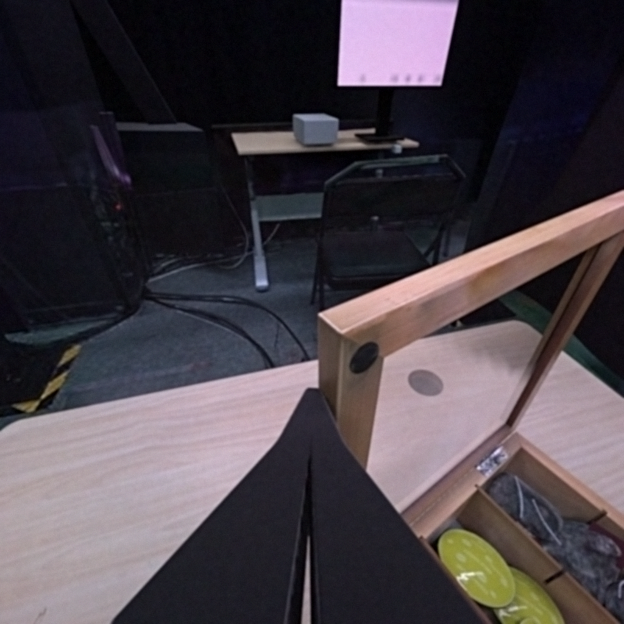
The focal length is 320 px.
**Question:** Please report the distance between the lens and the black folding chair at (359,256).
**Answer:** 1239 mm

**Question:** What distance separates the green topped capsule at (475,560) from the camera?
**Answer:** 237 mm

**Question:** Which is further off, the spot at pixel (273,404) or the spot at pixel (558,133)?
**Answer:** the spot at pixel (558,133)

**Question:** whats closer to the camera the spot at pixel (304,146) or the spot at pixel (14,441)
**Answer:** the spot at pixel (14,441)

